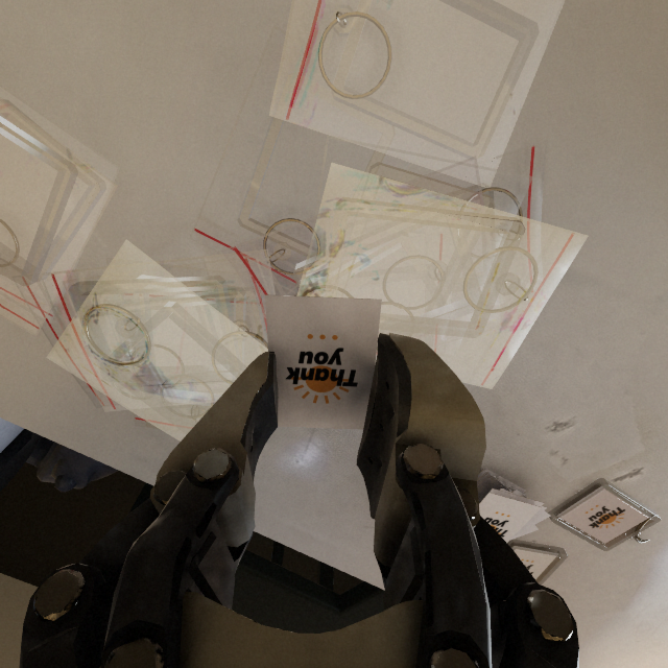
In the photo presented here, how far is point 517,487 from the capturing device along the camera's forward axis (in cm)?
24.2

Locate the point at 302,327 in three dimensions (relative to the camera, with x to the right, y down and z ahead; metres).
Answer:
(-0.010, -0.002, 0.120)

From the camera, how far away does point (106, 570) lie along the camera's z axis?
0.074 metres

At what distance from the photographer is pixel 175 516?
2.68 inches

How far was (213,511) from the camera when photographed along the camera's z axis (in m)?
0.073

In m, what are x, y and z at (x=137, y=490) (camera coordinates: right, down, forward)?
(-0.709, 0.562, 1.338)

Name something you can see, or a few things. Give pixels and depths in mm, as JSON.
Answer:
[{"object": "keychain", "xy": [563, 509], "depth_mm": 246}, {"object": "translucent rectangular packet", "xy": [164, 367], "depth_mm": 150}]

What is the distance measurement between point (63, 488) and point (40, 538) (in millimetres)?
1061

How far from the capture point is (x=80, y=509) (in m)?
1.392

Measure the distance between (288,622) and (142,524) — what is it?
69.6 cm

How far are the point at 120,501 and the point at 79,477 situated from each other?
0.726 m

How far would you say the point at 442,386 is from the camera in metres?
0.083

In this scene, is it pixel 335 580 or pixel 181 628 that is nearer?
pixel 181 628

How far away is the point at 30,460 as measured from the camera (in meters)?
0.861

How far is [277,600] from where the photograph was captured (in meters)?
0.588

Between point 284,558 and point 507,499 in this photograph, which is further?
point 284,558

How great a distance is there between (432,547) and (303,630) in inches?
29.15

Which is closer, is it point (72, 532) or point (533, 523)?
point (533, 523)
